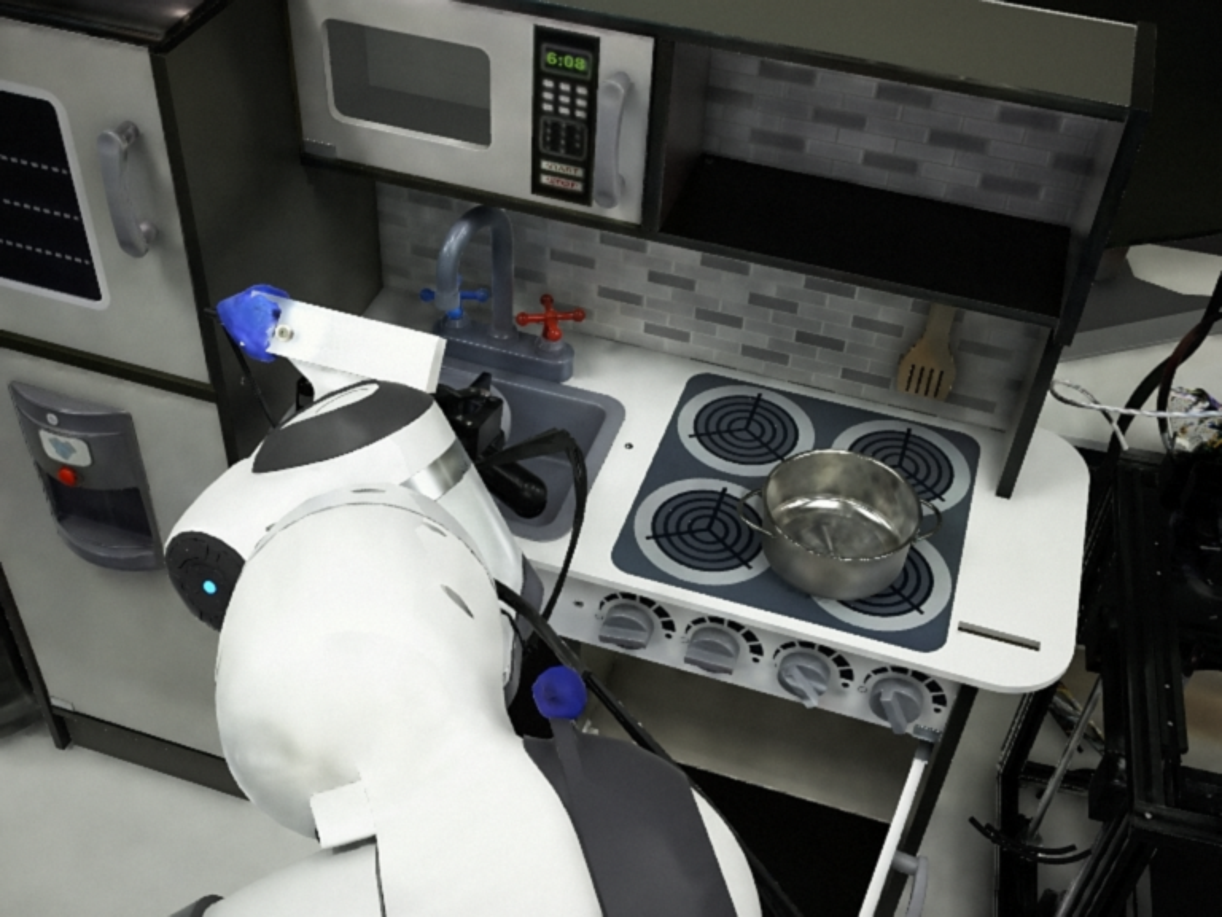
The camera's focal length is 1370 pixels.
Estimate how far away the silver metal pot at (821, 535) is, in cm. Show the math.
Actual size ≈ 12.5 cm
Edges: (777, 465), (895, 578)
Size in pixels = √((895 - 777)² + (578 - 465)²) = 163 px
Distance = focal length · actual size / size in pixels = 1370 · 12.5 / 163 = 105.1 cm
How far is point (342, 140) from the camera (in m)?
1.056
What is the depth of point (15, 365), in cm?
111.5
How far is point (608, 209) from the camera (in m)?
1.019
